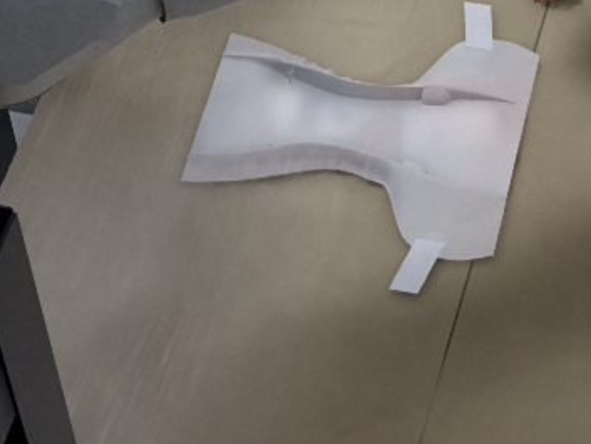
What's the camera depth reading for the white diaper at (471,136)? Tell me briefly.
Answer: 195 cm.
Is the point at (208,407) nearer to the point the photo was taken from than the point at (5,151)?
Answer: yes
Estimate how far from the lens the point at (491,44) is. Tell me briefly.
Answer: Around 202 cm.
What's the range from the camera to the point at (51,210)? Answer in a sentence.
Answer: That's 194 cm.
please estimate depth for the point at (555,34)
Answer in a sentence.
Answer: It's about 202 cm away.
